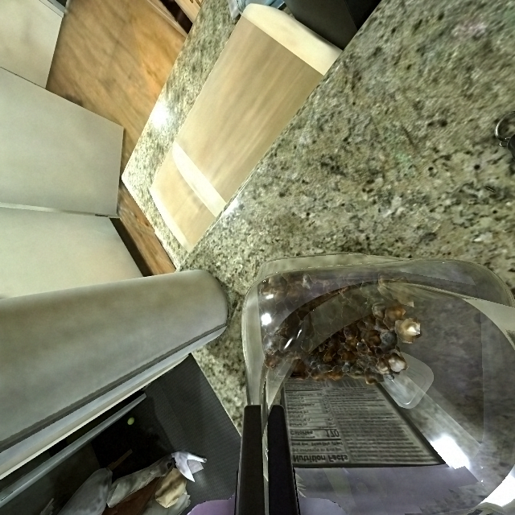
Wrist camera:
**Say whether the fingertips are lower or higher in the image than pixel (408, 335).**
lower

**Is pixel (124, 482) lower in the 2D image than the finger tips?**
yes

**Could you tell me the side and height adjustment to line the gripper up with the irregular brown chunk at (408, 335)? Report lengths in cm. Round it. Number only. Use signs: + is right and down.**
(+10, -1)

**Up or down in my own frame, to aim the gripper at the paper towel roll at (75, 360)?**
down

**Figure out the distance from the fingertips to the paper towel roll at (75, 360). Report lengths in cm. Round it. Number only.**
19

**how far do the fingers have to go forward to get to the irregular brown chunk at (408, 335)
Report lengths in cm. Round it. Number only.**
7

